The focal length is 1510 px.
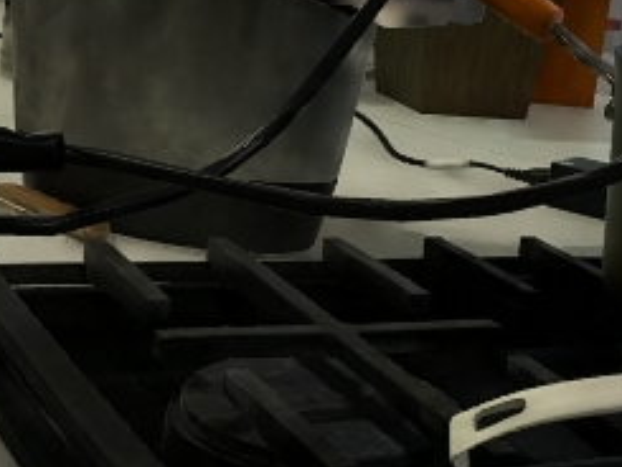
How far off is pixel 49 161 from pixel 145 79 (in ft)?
1.622

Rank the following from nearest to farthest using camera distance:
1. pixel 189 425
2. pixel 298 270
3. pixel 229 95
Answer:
pixel 189 425 → pixel 298 270 → pixel 229 95

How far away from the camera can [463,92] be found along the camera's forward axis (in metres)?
1.358

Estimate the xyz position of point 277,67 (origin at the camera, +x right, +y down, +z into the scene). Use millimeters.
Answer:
(-17, -86, 776)

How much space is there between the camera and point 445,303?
765mm

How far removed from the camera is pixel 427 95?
4.419 ft

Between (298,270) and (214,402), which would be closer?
(214,402)

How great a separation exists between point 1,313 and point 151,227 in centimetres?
24.4

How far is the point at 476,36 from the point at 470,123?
0.078m

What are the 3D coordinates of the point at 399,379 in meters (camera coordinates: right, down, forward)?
(0.032, 0.053, 0.546)

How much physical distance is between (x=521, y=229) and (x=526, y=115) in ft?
1.513

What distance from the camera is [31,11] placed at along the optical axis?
82.2 cm

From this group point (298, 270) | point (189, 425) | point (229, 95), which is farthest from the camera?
point (229, 95)

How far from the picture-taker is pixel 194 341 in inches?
22.17

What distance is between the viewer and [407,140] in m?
1.209

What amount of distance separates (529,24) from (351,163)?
0.398 metres

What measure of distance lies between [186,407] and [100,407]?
100 mm

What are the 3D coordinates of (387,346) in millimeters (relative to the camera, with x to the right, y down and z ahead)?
(30, 45, 601)

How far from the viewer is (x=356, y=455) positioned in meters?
0.551

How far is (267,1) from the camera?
2.513 ft

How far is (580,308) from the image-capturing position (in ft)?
2.618
